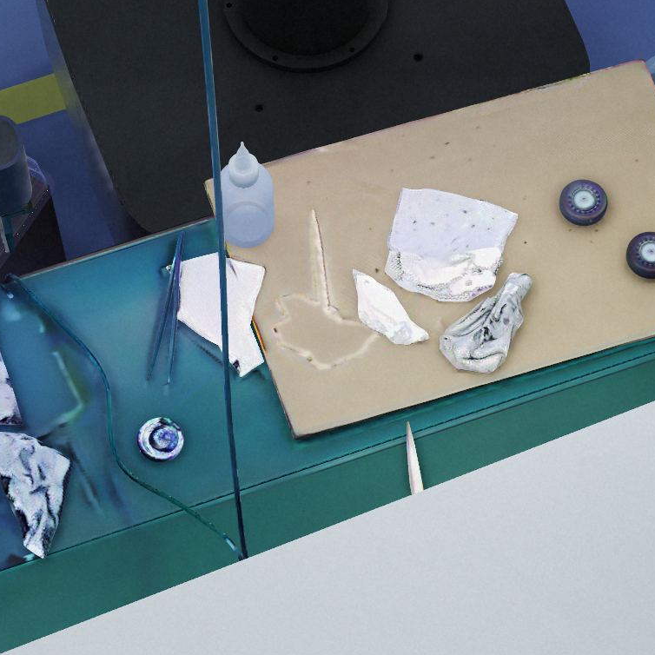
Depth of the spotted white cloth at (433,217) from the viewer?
Its depth is about 6.6 feet.
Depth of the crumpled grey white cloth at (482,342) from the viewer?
Its depth is about 6.5 feet.
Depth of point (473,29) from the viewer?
Its depth is about 8.6 feet.
